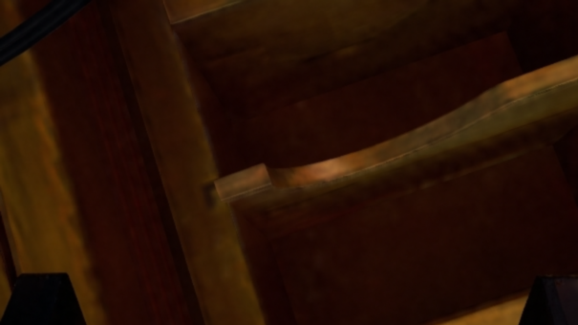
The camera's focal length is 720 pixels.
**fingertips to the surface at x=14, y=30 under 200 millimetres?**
yes

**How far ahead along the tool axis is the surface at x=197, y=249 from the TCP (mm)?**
79 millimetres

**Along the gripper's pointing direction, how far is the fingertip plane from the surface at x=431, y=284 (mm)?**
148 millimetres

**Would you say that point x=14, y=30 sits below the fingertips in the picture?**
no

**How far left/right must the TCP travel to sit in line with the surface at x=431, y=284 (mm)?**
65 millimetres right

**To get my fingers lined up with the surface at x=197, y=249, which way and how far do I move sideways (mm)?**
36 millimetres left

